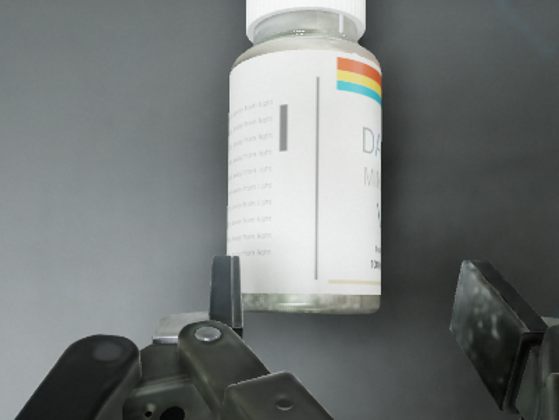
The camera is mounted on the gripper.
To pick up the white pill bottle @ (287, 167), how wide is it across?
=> around 4.8 centimetres
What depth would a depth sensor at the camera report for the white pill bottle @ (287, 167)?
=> around 18.8 centimetres
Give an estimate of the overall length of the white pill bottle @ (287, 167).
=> around 9.4 centimetres
